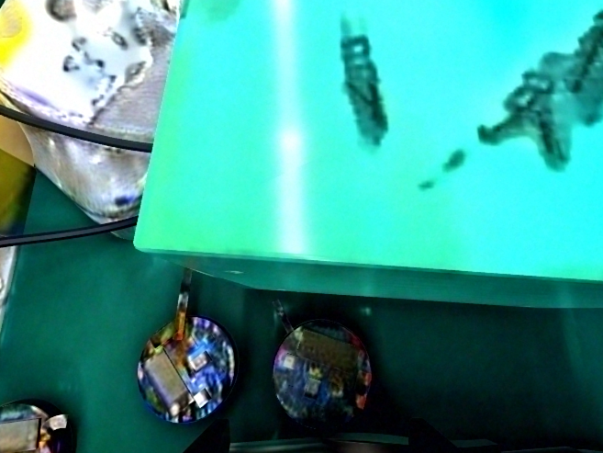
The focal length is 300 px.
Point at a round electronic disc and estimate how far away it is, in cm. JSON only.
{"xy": [331, 371], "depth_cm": 13.5}
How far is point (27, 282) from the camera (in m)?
0.158
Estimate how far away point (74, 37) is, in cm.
17.0
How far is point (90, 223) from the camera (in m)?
0.167
